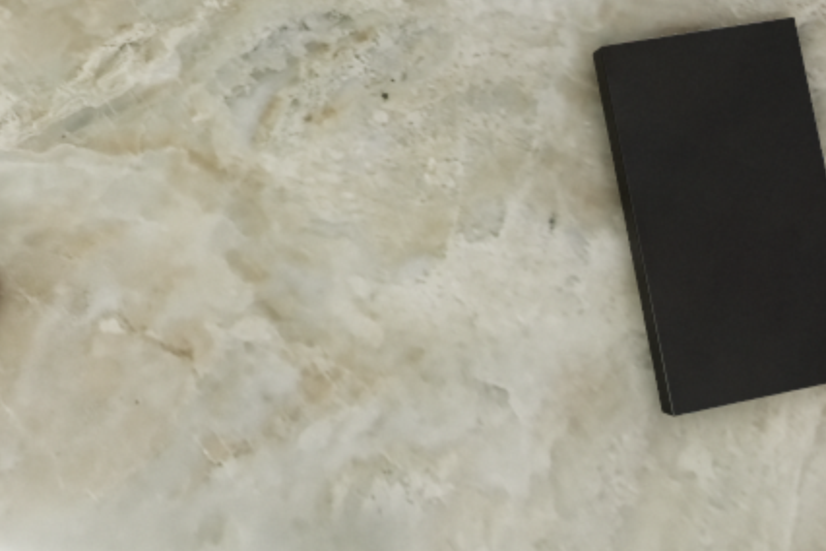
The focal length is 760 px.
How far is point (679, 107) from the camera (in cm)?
28.7
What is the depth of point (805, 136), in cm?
29.2
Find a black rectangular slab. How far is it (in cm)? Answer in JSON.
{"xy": [683, 140], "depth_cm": 28.6}
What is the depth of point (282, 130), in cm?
28.0
